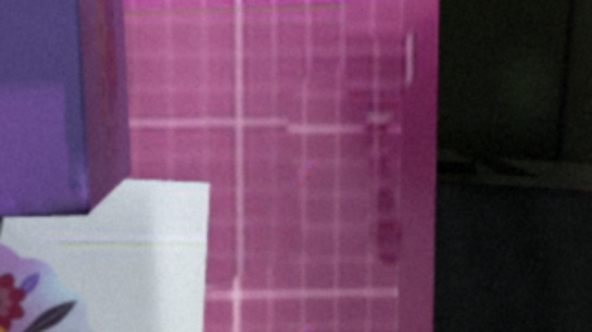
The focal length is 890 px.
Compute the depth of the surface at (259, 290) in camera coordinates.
Around 26.8 cm.

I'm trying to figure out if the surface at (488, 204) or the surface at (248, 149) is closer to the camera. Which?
The surface at (248, 149).

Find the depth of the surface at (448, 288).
Around 74.4 cm.

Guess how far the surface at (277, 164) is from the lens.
Around 26.3 cm.

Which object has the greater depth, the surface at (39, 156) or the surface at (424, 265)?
The surface at (424, 265).

